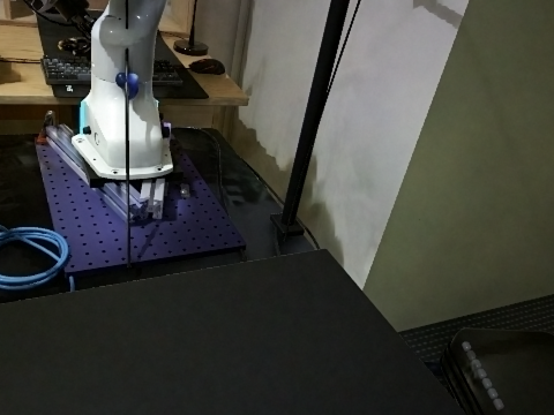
Input: Please estimate how far pixel (13, 262) lies from the black gooseneck lamp at (182, 48).
A. 111cm
B. 230cm
Output: A. 111cm
Input: Please estimate how far pixel (65, 353) lies from pixel (270, 34).
A. 173cm
B. 102cm
Output: A. 173cm
Input: Please estimate how far pixel (447, 104) lies from pixel (230, 140).
A. 488cm
B. 262cm
C. 141cm
D. 908cm
Output: C. 141cm
Input: Please estimate how far pixel (421, 66) lies from pixel (95, 92).
A. 81cm
B. 278cm
C. 44cm
D. 150cm
Output: A. 81cm
Input: Pixel (95, 92) nearer to the lens than the black gooseneck lamp at (182, 48)?
A. Yes
B. No
Output: A. Yes
Input: How far from the camera would you say pixel (13, 262) is?
A. 138cm
B. 76cm
Output: B. 76cm
Input: which one closer to camera, pixel (230, 140) or pixel (270, 34)?
A. pixel (230, 140)
B. pixel (270, 34)
Output: B. pixel (270, 34)
